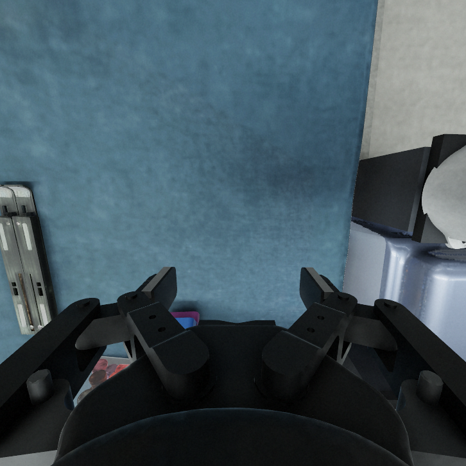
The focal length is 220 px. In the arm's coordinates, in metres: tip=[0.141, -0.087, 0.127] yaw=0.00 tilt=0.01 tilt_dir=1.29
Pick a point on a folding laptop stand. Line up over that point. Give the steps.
Folding laptop stand: at (34, 299)
Going straight down, the gripper lands at: (239, 223)
Offset right in the picture ≈ -0.366 m
Offset up in the picture ≈ -0.136 m
Picture right, in the arm's axes = (cos(yaw), sin(yaw)) = (cos(0.00), sin(0.00)) = (1.000, 0.000)
Picture up, in the arm's axes = (-sin(yaw), cos(yaw)) = (0.000, 1.000)
Move = offset right * picture right + offset up * picture up = -0.366 * (1.000, 0.000) + (-0.136) * (0.000, 1.000) = (-0.366, -0.136) m
Target = tip + move = (0.141, -0.087) + (-0.366, -0.136) = (-0.225, -0.223) m
Distance to move = sqrt((-0.366)^2 + (-0.136)^2) = 0.390 m
Lined up before moving (within 0.02 m)? 0.390 >= 0.02, so no
